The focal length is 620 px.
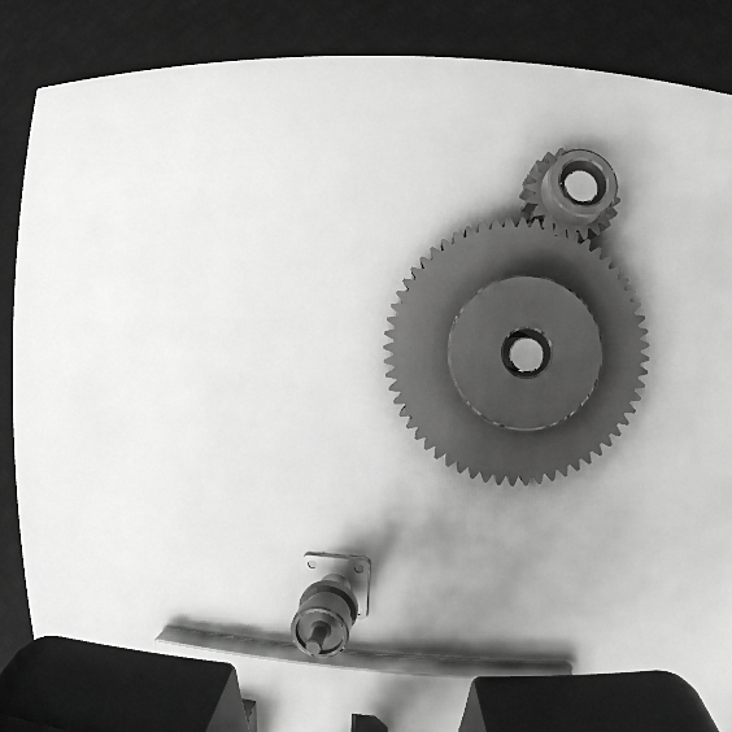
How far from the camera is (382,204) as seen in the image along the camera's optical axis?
0.150 metres

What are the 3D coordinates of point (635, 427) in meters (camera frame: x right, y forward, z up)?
(0.068, 0.145, -0.015)

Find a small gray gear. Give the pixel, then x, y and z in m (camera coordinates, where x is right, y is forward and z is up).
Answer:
(544, 179), at (0.040, 0.131, 0.042)

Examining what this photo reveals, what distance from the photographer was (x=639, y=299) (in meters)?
0.144

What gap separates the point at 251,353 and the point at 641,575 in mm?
119

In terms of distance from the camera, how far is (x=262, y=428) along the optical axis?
0.511ft

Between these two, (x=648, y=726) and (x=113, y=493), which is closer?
(x=648, y=726)

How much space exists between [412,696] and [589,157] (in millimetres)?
140

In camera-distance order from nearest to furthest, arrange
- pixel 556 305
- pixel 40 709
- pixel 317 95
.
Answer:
1. pixel 40 709
2. pixel 556 305
3. pixel 317 95

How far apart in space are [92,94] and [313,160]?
0.239 ft

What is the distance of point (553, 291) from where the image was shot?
0.126 metres

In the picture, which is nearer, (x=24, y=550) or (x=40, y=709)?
(x=40, y=709)

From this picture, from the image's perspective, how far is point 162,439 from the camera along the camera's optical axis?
0.159 meters

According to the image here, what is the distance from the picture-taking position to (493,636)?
15.1 centimetres

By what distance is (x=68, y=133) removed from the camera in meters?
0.159

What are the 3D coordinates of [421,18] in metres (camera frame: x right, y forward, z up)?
(0.015, 0.152, 0.097)

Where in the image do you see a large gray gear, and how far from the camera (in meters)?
(549, 284), 0.126 meters

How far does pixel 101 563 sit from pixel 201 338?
0.244 ft

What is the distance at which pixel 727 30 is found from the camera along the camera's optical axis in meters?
0.142
